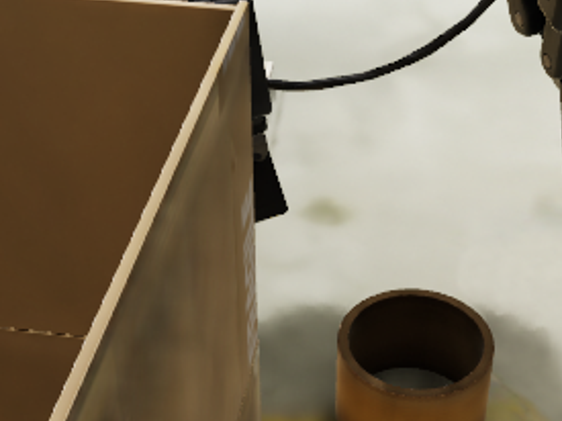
How far is pixel <82, 115> from where the picture was taken (cm)? No need to be exact. 35
What's the range from the camera to pixel <509, 195> (cm)? No need to be exact. 84
Checking: how far is pixel <3, 270> from my camera right now (cm)? No need to be exact. 40
Distance of pixel <103, 82> from the lens (cm)? No need to be exact. 35
